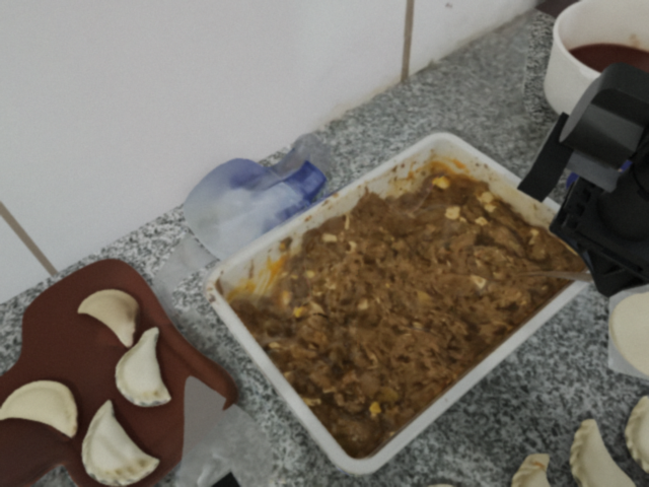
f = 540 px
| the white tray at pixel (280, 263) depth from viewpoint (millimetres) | 688 |
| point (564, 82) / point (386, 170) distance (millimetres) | 351 |
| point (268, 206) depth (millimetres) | 752 |
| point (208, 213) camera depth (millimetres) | 777 |
